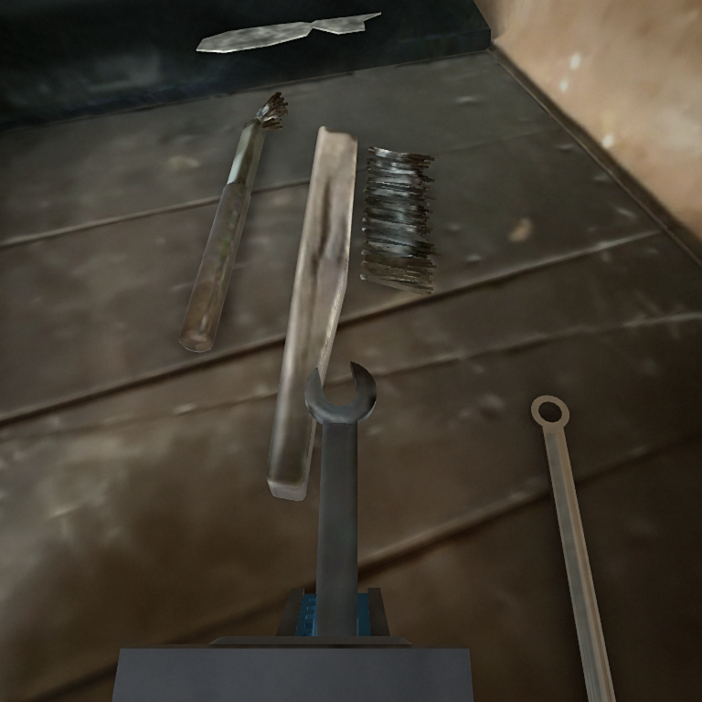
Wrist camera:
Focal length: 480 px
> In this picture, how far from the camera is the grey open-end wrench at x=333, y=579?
142 mm
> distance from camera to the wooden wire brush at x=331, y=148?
279 mm
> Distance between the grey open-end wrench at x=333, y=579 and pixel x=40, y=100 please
329 mm
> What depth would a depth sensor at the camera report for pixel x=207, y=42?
291 mm
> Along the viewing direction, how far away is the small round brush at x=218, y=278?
238 mm
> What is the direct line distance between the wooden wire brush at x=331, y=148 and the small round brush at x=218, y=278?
107 mm
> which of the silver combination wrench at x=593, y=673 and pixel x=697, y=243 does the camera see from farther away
Pixel x=697, y=243
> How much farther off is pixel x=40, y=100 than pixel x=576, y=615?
122 mm
